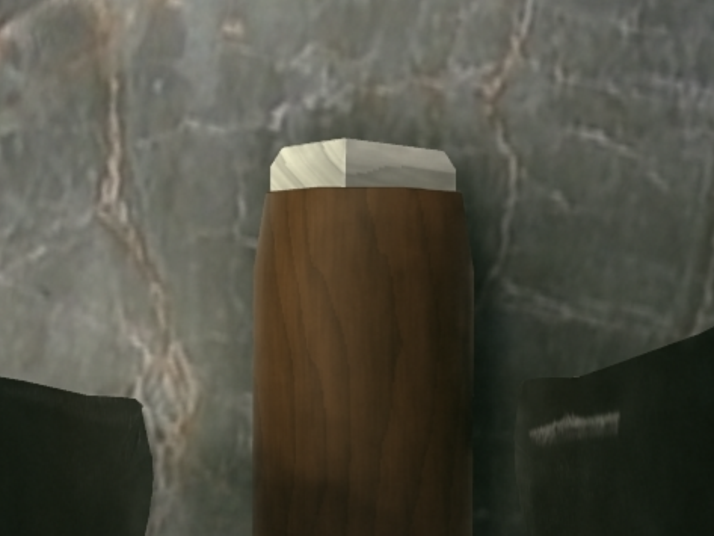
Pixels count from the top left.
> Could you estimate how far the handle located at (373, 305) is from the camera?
around 4.0 inches
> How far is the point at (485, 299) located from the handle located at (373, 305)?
around 1.2 inches
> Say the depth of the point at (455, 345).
around 4.2 inches
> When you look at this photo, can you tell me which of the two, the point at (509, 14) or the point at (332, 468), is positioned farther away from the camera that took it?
the point at (509, 14)
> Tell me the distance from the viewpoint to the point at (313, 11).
around 5.1 inches
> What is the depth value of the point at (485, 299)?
around 5.1 inches
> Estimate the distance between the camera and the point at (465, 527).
around 4.3 inches
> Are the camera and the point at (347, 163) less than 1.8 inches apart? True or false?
false
